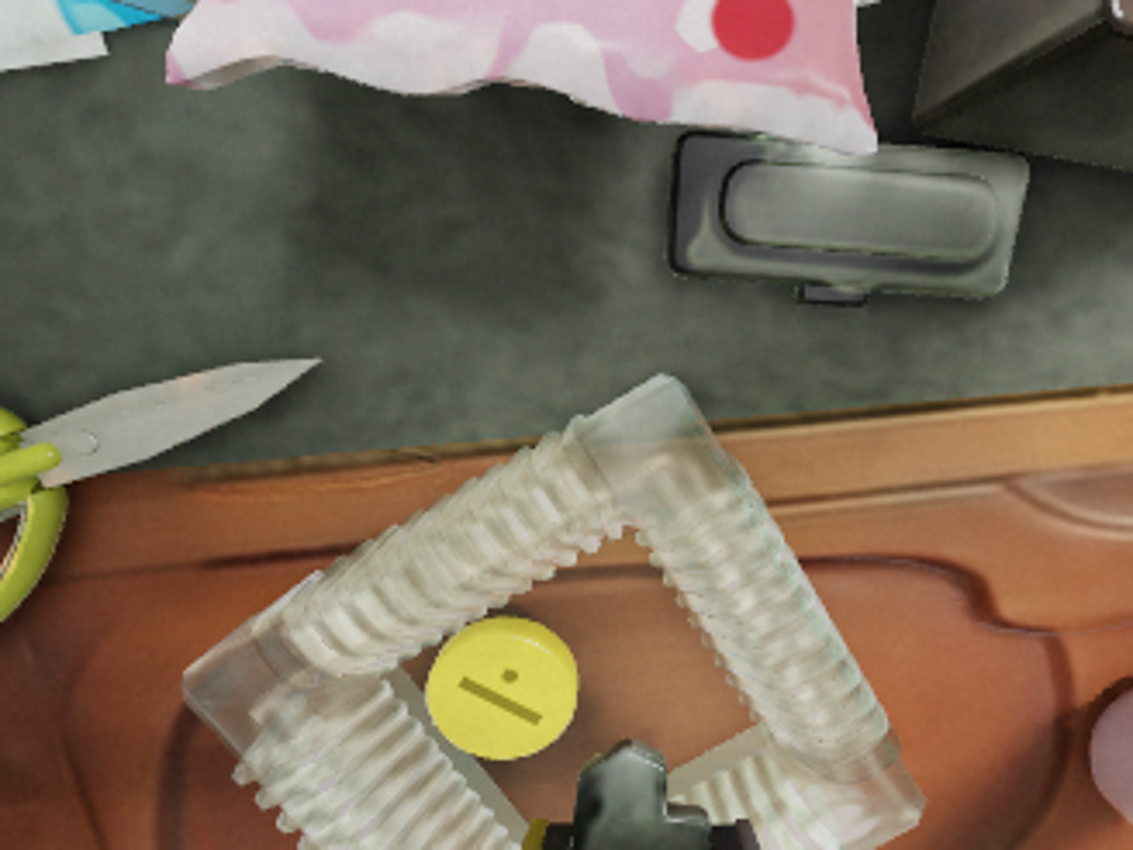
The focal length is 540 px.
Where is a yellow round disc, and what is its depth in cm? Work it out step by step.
Pixel: (481, 706)
Edges: (425, 689), (576, 689)
Size in pixels = 576 - 425 = 151 px
Physical size: about 4.6 cm
Distance = focal length * physical size / size in pixels = 540 * 4.6 / 151 = 16.5 cm
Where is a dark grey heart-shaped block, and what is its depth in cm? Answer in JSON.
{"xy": [613, 810], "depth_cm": 15.0}
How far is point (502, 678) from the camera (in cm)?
16.7
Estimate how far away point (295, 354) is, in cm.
16.7
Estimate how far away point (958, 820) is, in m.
0.22
